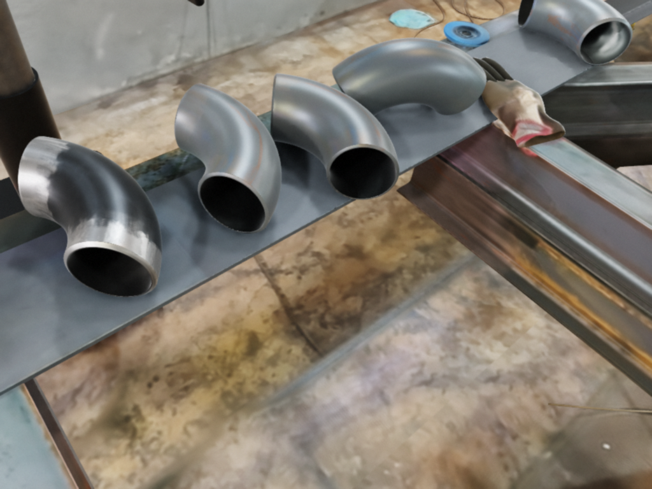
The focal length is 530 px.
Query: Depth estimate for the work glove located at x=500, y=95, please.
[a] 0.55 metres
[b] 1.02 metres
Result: b
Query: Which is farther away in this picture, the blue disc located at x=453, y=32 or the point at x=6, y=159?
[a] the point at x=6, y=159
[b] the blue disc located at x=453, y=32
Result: a
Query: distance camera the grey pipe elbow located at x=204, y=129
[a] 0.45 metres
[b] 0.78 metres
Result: b
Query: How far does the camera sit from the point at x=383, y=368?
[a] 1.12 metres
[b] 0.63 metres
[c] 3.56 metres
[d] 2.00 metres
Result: d
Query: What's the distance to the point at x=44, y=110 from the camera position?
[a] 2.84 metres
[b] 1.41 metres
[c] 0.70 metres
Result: b
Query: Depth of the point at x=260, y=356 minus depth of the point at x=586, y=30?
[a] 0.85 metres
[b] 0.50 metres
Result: a
